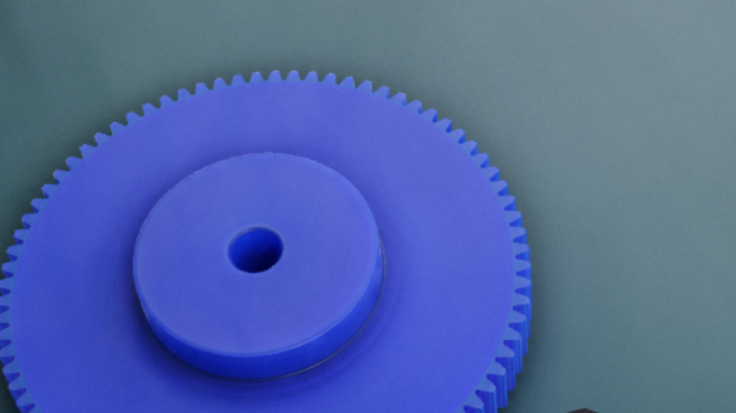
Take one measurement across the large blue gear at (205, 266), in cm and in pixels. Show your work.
Actual size ≈ 12.3 cm
Edges: (7, 249), (531, 296)
Apparent size = √((531 − 7)² + (296 − 249)²) = 526 px
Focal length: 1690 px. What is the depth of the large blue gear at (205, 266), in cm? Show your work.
Depth = focal length × actual size ÷ apparent size = 1690 × 12.3 ÷ 526 = 39.5 cm
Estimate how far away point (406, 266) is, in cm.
38.4
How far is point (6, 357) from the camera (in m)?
0.378
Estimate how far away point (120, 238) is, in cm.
39.5
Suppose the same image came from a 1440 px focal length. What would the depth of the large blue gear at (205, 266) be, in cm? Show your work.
Depth = focal length × actual size ÷ apparent size = 1440 × 12.3 ÷ 526 = 33.7 cm
